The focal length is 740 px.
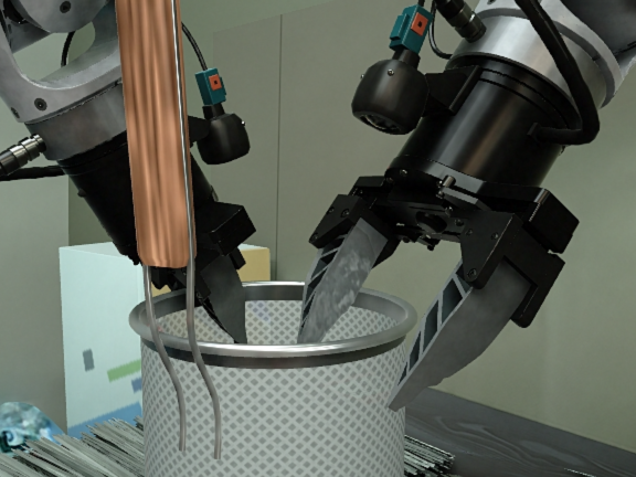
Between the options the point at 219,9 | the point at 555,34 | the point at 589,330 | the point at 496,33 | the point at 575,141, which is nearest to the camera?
the point at 555,34

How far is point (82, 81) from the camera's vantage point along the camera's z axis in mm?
364

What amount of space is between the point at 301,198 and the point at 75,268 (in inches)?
15.84

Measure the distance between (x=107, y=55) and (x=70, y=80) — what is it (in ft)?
0.082

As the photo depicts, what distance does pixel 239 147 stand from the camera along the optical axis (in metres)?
0.451

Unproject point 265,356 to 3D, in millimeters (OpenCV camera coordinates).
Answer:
(-24, 53, 330)

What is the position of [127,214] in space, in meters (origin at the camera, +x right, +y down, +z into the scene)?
(-0.105, -0.013, 0.401)

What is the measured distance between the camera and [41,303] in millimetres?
1984

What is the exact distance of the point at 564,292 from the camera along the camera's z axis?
854 mm

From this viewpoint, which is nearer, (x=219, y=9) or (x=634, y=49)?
(x=634, y=49)

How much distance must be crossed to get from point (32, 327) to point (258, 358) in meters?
1.811

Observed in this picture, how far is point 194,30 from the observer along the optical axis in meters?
1.457

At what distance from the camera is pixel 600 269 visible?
820 mm

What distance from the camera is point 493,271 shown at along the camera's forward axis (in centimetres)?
29.2

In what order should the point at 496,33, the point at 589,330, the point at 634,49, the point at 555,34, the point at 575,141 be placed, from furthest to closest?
the point at 589,330 → the point at 634,49 → the point at 496,33 → the point at 575,141 → the point at 555,34

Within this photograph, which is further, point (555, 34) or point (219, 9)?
point (219, 9)

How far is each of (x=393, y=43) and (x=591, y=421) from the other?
632mm

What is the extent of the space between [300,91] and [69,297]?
53.1 cm

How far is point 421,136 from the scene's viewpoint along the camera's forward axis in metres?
0.352

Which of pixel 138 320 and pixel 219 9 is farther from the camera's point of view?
pixel 219 9

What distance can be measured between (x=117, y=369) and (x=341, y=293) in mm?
865

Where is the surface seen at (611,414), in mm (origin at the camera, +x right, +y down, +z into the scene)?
(316, 190, 816)

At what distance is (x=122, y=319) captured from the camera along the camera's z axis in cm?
114.8
